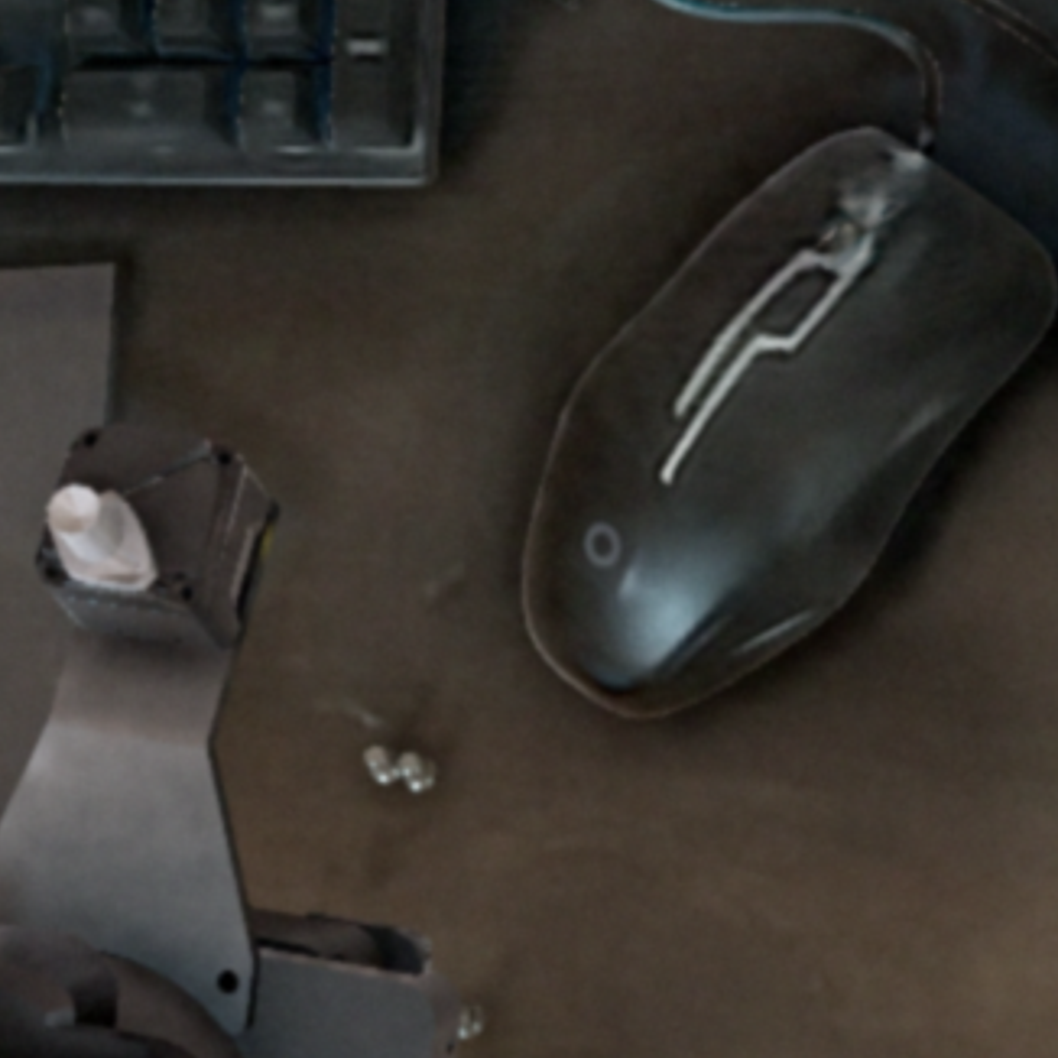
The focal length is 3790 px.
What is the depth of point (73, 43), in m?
0.77
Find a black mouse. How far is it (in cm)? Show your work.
Location: (751, 517)
Endpoints: (571, 682), (948, 172)
Size in pixels = √((948 - 571)² + (682 - 172)²) = 634 px
Real size ≈ 12.2 cm
Depth = focal length · real size / size in pixels = 3790 · 12.2 / 634 = 72.9 cm
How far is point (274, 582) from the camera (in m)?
0.76
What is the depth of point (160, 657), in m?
0.56
